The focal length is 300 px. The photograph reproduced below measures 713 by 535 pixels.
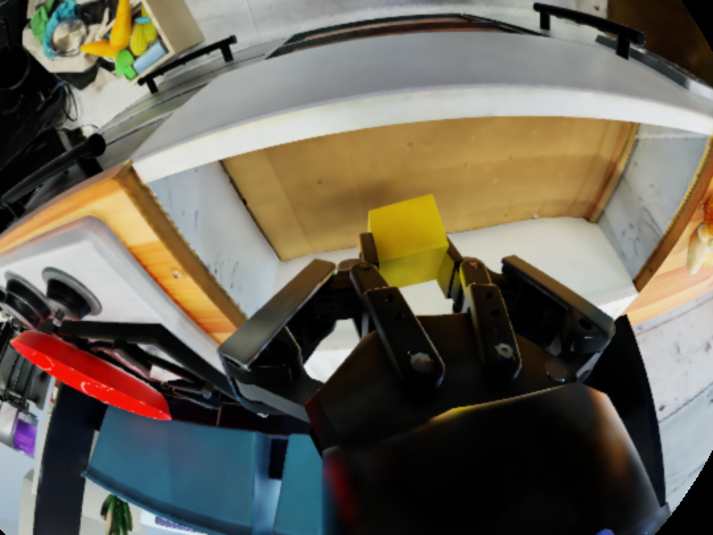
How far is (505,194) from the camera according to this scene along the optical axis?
8.70 inches

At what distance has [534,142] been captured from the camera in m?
0.175

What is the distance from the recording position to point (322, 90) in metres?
0.098

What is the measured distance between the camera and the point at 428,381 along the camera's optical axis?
6.9 centimetres

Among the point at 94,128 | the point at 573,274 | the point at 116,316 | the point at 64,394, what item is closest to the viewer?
the point at 116,316

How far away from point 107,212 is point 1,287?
0.699ft

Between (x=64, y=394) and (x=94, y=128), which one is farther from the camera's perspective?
(x=94, y=128)

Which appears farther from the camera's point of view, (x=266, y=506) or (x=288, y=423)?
(x=288, y=423)

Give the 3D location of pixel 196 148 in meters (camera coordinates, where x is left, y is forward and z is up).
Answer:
(0.060, 0.095, 0.045)

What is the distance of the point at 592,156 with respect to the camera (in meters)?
0.180

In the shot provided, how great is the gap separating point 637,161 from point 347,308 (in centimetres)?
26.0

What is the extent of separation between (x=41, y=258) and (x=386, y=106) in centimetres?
19.7

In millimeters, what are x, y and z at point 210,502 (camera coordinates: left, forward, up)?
(130, 195, -226)

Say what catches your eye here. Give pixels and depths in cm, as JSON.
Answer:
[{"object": "radish plant", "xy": [122, 511], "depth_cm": 19.4}, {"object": "stove knob", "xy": [64, 299], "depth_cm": 11.1}, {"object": "red plate", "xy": [75, 374], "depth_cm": 22.3}, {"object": "yellow block", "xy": [396, 233], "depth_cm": 15.5}, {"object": "blue planter", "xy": [145, 461], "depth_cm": 21.9}]

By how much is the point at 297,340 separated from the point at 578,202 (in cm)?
28.0

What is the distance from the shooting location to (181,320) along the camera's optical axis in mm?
156

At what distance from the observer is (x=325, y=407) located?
2.67 inches

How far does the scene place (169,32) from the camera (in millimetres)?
323
